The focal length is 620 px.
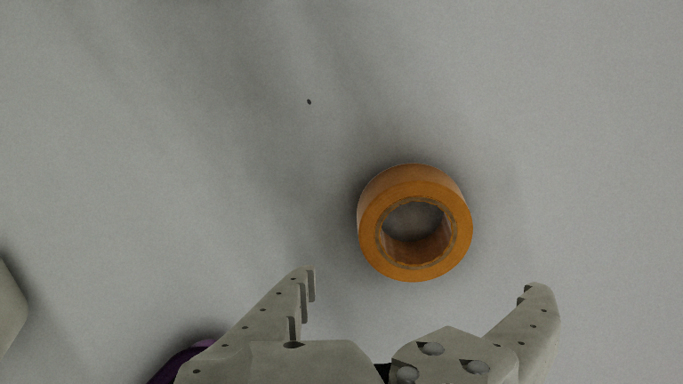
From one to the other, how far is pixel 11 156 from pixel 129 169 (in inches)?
1.69

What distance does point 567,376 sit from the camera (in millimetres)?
275

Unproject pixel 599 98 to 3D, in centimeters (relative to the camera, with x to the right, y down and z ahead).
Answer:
(9.3, -3.4, 22.4)

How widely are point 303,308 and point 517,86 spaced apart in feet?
0.358

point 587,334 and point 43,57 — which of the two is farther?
point 587,334

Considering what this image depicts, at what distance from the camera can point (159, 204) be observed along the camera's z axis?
0.238m

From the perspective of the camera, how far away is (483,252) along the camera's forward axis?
249 millimetres

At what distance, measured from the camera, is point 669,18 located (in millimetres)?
213

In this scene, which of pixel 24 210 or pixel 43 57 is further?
pixel 24 210

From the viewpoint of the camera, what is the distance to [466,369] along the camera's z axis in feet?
0.397

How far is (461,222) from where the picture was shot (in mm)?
223

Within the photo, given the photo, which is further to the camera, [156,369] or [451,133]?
[156,369]

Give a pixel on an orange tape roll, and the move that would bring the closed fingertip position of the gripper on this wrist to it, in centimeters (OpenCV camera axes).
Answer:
(429, 258), offset (2.8, -0.2, 2.7)

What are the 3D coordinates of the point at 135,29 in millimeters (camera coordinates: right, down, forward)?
(-70, -55, 211)

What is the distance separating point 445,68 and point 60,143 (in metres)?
0.142

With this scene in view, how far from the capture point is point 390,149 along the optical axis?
23.0cm

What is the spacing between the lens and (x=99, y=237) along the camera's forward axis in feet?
0.799
